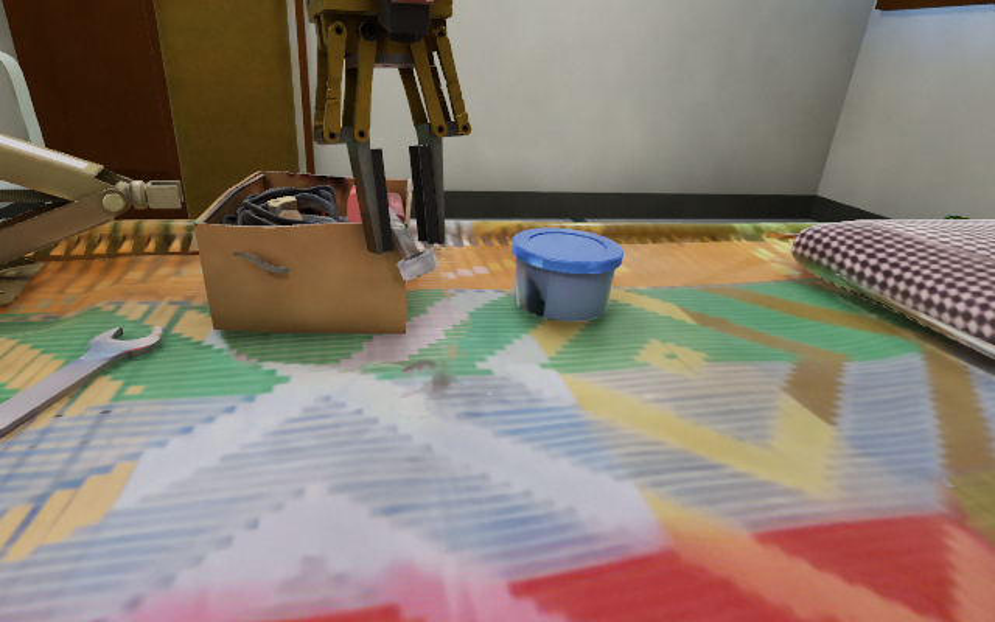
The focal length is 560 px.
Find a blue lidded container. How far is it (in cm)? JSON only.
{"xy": [568, 300], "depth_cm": 47.5}
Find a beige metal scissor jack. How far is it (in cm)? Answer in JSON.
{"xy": [92, 188], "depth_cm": 46.5}
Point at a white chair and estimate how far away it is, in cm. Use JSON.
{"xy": [22, 100], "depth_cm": 109.6}
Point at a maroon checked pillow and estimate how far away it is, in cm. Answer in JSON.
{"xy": [871, 254], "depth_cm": 55.5}
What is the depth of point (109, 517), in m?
0.260
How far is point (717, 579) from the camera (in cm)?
25.1
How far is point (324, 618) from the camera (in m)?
0.224
